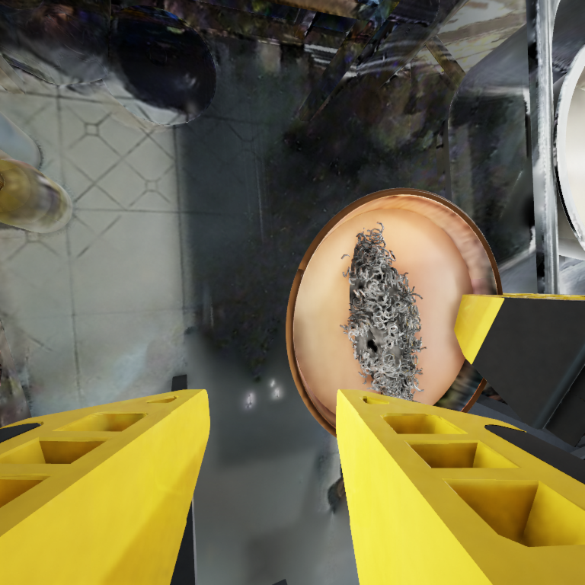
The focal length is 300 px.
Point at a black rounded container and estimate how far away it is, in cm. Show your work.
Pixel: (145, 52)
Endpoints: (152, 122), (169, 12)
Apparent size = √((169 - 152)² + (122 - 12)²) = 111 px
Real size ≈ 30.0 cm
Distance = focal length · real size / apparent size = 300 · 30.0 / 111 = 81.1 cm
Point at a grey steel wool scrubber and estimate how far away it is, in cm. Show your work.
Pixel: (385, 338)
Endpoints: (349, 317), (418, 310)
Apparent size = √((418 - 349)² + (317 - 310)²) = 69 px
Real size ≈ 3.3 cm
Distance = focal length · real size / apparent size = 300 · 3.3 / 69 = 14.3 cm
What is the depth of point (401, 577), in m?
0.038
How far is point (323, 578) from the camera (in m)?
1.190
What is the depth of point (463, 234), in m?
0.159
